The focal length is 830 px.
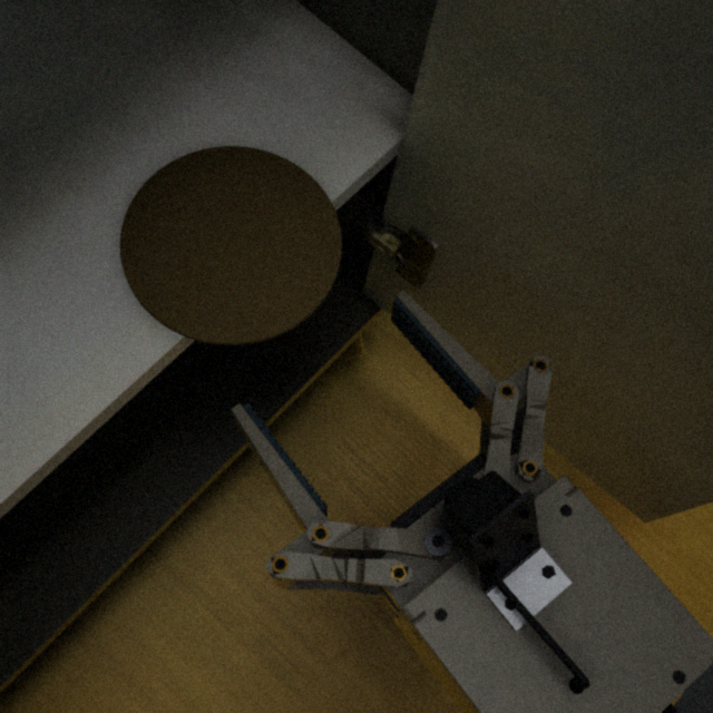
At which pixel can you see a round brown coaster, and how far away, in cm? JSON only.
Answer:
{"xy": [270, 269], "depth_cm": 37.3}

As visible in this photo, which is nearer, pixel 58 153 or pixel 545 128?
pixel 545 128

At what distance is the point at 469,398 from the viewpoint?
34.5 cm

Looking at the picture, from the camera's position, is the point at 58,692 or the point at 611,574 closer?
the point at 611,574

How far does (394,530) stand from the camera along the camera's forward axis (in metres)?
0.308

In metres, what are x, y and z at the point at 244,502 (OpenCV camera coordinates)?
(-0.088, 0.116, 0.655)

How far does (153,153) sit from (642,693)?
306 mm

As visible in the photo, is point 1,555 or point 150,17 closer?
point 150,17

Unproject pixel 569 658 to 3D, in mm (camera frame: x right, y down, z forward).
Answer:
(71, 101, 276)

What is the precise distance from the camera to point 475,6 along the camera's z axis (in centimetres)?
30.5

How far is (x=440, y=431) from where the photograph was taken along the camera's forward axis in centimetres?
68.8

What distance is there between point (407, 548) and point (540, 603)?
0.051 m

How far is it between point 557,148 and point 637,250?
55mm

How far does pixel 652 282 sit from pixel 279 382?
0.275 m

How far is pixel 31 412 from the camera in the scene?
0.346 m

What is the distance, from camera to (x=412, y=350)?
709 millimetres

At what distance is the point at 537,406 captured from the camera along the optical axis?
33.0 centimetres

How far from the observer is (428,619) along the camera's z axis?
0.291m
